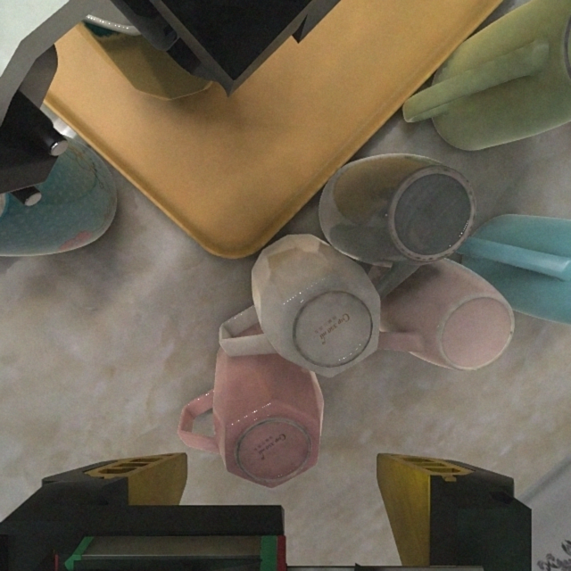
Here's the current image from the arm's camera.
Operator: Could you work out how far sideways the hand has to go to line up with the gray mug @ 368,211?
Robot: 5cm to the right to line up with the gray mug @ 368,211.
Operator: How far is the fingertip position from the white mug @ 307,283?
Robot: It's 9cm.
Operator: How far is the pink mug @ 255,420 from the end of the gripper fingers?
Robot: Estimated at 3cm.
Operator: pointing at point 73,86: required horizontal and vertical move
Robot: Approximately 14cm to the left and 23cm up.
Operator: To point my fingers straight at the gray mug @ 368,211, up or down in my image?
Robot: Up in the wrist-cam view.
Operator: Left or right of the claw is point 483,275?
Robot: Right, as far as I can tell.
